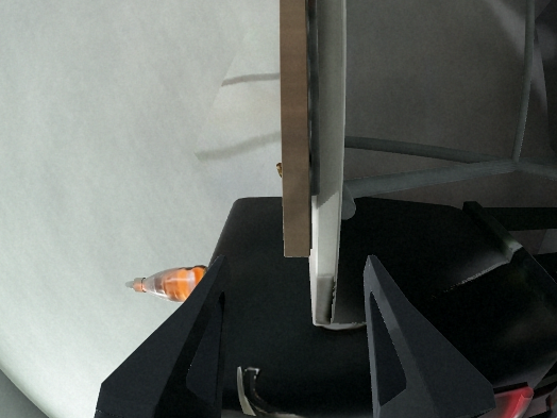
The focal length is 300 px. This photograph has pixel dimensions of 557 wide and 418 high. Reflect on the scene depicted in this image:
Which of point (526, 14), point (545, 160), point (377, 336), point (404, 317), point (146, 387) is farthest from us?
point (545, 160)

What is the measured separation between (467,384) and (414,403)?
16 mm

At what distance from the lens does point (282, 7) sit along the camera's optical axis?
0.377ft

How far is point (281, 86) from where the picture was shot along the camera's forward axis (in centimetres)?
12.3

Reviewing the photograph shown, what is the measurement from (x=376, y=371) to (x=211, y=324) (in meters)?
0.070

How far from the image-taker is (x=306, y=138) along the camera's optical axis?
12.6 cm

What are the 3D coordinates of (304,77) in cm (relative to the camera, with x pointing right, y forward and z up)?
(1.0, 12.1, 5.6)

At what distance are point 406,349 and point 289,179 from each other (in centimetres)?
8.3

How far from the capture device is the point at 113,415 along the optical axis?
0.056 m

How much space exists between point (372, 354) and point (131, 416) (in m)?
0.093

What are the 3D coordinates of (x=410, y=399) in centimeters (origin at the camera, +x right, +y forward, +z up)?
(3.7, 6.8, -5.4)

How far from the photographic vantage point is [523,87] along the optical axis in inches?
12.35

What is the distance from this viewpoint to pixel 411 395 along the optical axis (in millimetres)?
68

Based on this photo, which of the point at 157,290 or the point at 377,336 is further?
the point at 157,290

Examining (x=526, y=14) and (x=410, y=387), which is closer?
(x=410, y=387)

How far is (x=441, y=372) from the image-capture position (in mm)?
63

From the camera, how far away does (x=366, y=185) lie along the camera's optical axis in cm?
29.2

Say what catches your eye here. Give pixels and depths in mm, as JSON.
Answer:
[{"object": "thin rectangular panel", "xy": [292, 141], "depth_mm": 127}]
